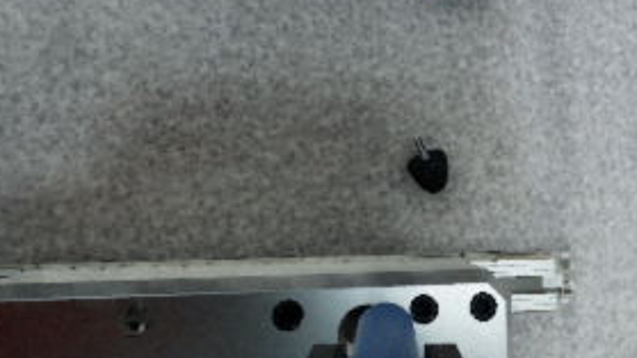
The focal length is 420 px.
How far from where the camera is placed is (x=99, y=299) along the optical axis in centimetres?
14.5

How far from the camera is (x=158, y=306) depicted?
0.472ft

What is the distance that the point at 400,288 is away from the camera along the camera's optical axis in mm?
141

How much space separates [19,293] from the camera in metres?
0.15

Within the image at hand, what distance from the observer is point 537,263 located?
0.574ft

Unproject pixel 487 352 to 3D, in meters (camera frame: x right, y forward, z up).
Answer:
(0.061, 0.138, -0.059)

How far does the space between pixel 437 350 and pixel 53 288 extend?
122mm

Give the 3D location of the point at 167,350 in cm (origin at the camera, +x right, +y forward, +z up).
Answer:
(-4.3, 14.3, -5.3)

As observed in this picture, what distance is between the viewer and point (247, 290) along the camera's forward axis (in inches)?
5.64

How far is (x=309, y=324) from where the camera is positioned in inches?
5.56

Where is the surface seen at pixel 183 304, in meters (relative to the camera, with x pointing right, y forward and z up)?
(-0.039, 0.143, -0.039)

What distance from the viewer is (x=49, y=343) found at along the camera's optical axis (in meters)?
0.14

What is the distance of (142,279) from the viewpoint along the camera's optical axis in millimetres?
150
